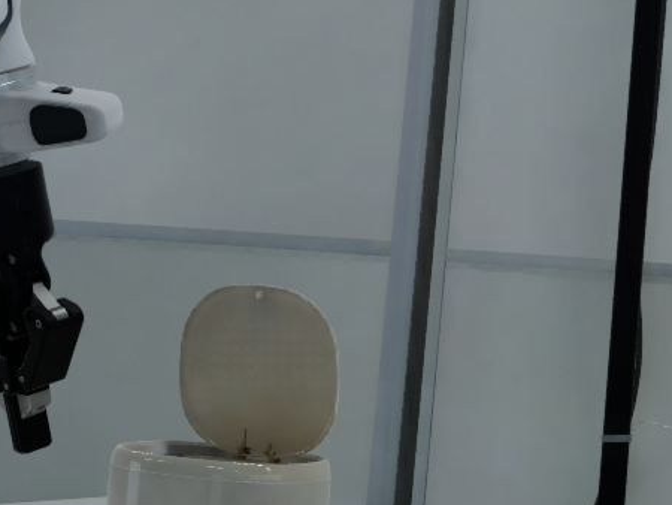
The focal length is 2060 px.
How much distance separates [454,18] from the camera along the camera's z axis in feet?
7.36

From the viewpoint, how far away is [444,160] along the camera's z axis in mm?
2241

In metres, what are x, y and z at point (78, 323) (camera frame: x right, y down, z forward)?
(-0.151, 0.042, 1.218)

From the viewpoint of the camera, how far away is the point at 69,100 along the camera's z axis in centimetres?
120.0

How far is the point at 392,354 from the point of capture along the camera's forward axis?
2263mm

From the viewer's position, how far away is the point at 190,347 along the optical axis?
1.37 meters

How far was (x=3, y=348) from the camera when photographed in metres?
1.24

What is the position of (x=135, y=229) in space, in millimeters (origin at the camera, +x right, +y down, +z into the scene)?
(-235, -27, 2428)

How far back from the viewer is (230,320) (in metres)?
1.36

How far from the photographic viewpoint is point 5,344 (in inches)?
48.83

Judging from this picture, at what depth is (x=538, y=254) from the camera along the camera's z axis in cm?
218.6

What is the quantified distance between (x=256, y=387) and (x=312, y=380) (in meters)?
0.04

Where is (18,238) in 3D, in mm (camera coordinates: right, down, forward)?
(-186, -8, 1218)
